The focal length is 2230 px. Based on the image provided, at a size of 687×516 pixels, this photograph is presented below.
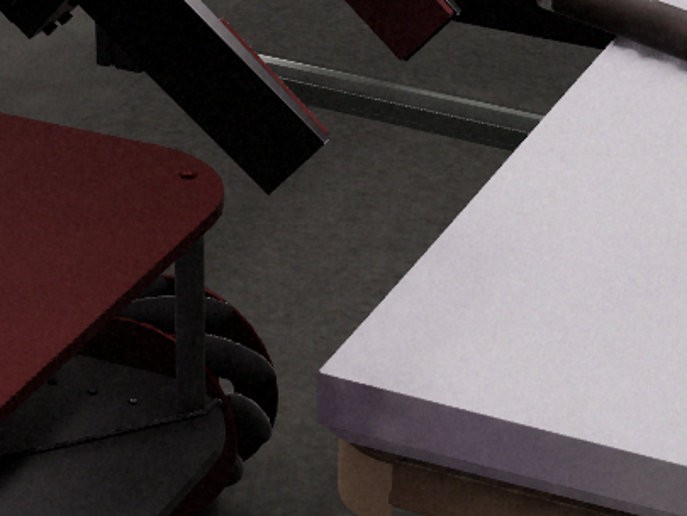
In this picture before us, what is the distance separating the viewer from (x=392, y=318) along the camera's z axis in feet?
2.298

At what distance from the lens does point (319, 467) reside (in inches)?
70.15

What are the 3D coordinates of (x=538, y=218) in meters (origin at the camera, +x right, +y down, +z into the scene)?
(0.067, -0.014, 0.766)

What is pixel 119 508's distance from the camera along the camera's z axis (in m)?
1.449

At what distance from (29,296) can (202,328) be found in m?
0.219

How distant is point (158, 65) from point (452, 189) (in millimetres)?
1654

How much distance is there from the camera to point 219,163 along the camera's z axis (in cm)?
227.6

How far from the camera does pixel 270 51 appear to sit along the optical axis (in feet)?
8.335

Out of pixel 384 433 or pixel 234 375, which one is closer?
pixel 384 433

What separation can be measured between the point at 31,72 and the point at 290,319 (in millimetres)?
620

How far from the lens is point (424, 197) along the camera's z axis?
7.276 ft

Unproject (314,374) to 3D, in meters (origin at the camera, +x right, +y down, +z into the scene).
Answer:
(-0.025, 0.099, 1.910)

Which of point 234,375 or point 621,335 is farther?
point 234,375

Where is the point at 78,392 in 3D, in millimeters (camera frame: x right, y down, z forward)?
(-185, 95, 1575)

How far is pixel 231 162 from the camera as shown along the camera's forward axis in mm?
2280

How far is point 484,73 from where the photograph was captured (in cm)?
249.9

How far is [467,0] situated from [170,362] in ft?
2.764

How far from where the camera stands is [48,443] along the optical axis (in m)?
1.516

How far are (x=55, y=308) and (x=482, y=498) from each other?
67.5 cm

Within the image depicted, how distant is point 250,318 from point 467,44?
2.262 ft
